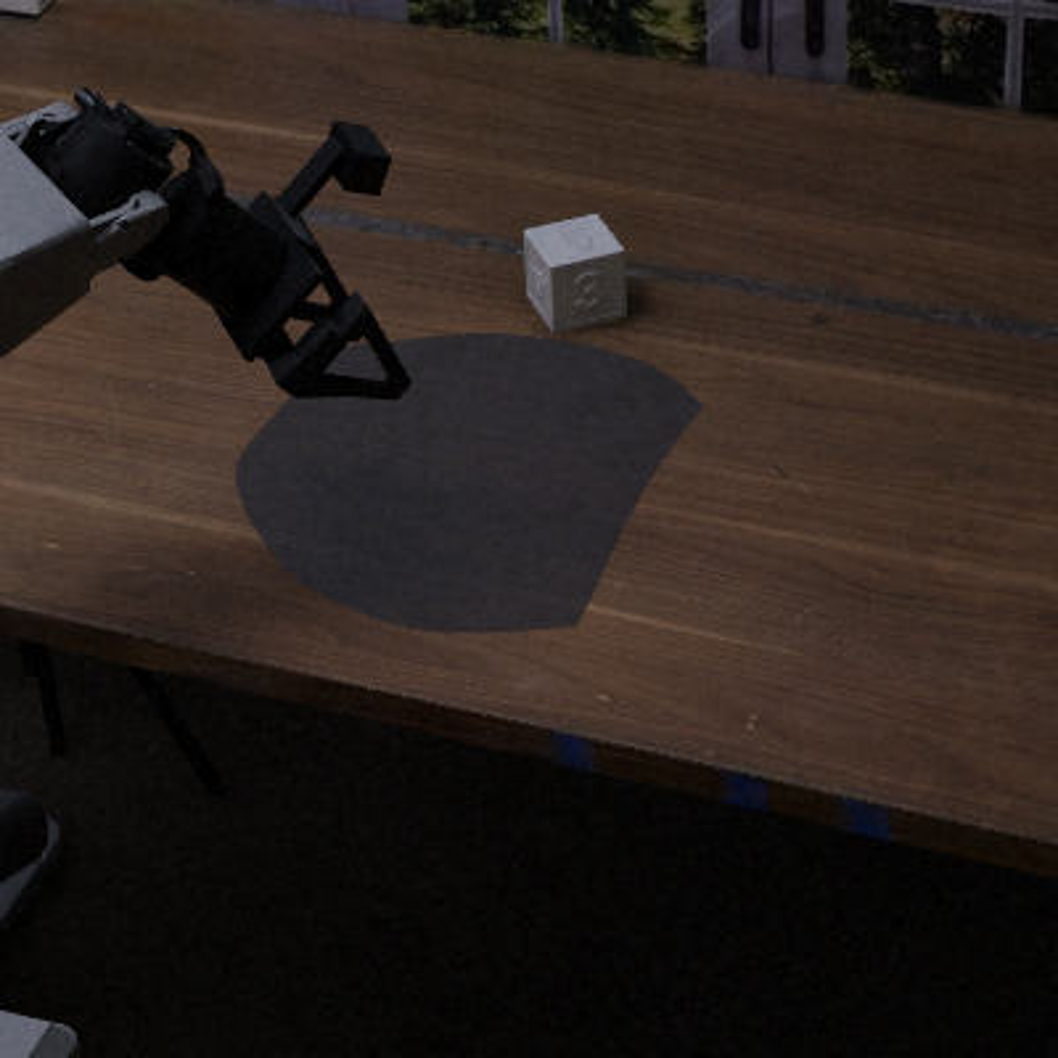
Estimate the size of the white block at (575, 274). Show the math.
Actual size ~ 7.0 cm
Edges: (563, 221), (587, 324)
Apparent size = sqrt((587 - 563)**2 + (324 - 221)**2) = 106 px
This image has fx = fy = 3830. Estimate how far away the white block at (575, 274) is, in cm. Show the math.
Depth = focal length * actual size / apparent size = 3830 * 7.0 / 106 = 252.9 cm
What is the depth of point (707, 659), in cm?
216.9
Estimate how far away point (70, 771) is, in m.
3.536
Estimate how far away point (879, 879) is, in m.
3.313
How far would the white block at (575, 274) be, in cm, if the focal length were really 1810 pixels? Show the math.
Depth = focal length * actual size / apparent size = 1810 * 7.0 / 106 = 119.5 cm
